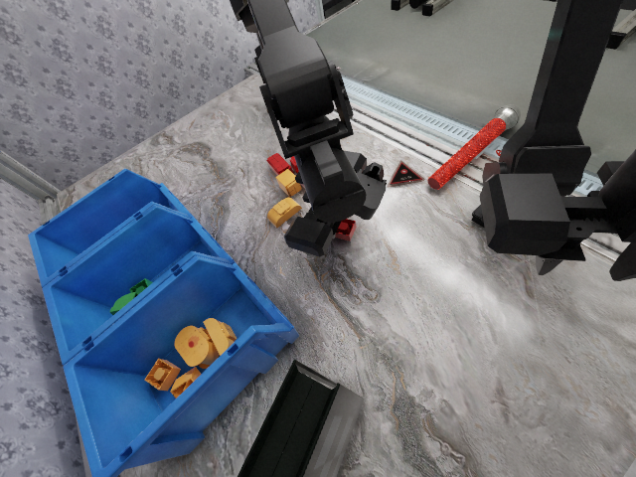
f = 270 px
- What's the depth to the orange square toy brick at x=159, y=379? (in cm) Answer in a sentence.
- The depth is 39.2 centimeters.
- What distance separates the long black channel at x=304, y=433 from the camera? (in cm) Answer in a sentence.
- The camera is 19.8 centimeters from the long black channel at x=304, y=433.
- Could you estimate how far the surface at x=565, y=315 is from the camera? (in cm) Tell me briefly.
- Estimated at 35.4 centimeters.
